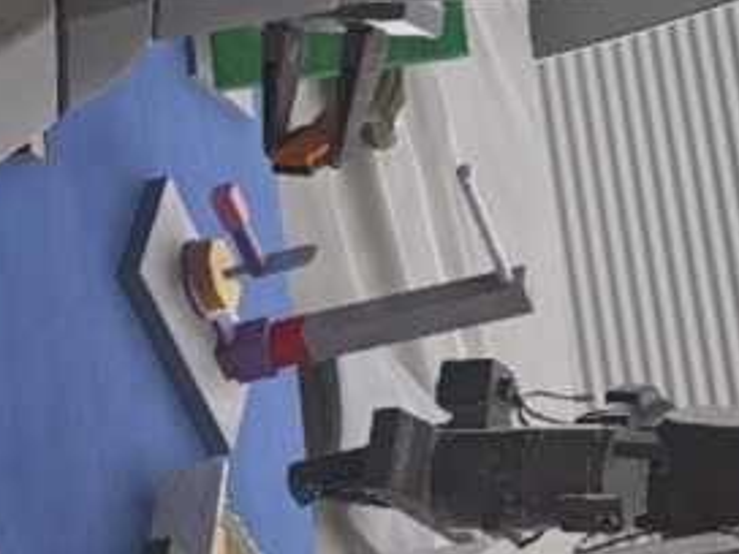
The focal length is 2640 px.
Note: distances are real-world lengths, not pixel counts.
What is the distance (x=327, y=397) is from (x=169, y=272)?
292 millimetres

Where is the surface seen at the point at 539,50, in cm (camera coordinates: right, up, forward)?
(18.7, 24.9, 288.9)

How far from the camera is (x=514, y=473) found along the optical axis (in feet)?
4.733

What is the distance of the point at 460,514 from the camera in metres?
1.468

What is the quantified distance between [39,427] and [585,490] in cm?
30.0

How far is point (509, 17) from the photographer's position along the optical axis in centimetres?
278.0

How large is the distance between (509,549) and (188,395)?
497 mm

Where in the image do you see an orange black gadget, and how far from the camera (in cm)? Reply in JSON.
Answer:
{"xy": [313, 153], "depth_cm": 147.8}

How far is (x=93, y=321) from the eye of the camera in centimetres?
155.3

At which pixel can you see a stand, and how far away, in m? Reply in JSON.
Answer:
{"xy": [156, 291], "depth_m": 1.605}

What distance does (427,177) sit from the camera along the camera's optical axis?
237.0cm

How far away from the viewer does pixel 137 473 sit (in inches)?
61.64

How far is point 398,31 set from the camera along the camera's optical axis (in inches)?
58.89

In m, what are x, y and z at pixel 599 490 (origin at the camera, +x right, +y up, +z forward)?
(0.123, -0.114, 1.416)

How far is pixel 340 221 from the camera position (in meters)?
2.104
